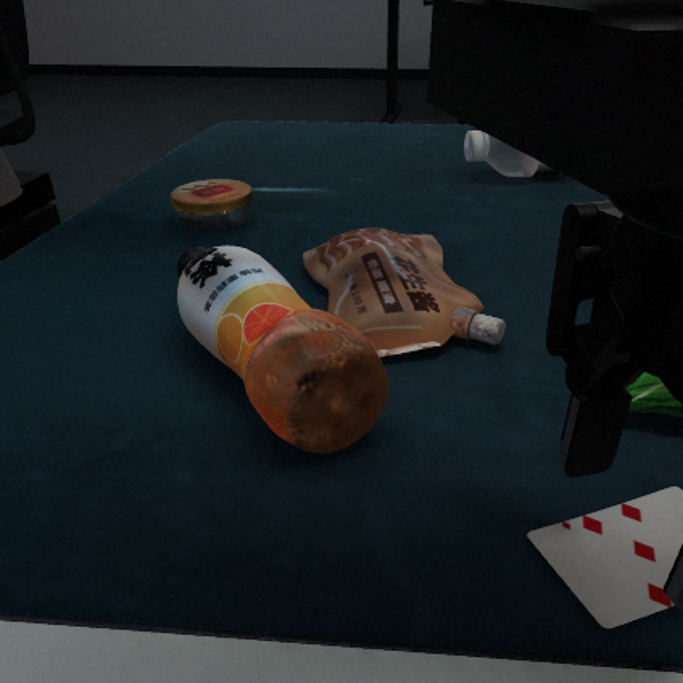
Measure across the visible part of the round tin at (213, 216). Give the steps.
True span ≈ 7.2 cm
Edge pixels: (175, 220), (252, 214)
Span in pixels = sqrt((252 - 175)^2 + (220 - 214)^2) = 77 px
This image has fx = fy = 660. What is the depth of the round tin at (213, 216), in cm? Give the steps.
Distance = focal length * true span / span in pixels = 660 * 7.2 / 77 = 61.7 cm
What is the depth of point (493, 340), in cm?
42.3
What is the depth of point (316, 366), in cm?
30.9
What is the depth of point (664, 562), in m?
0.282
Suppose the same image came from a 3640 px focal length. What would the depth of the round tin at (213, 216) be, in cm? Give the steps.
Distance = focal length * true span / span in pixels = 3640 * 7.2 / 77 = 340.4 cm
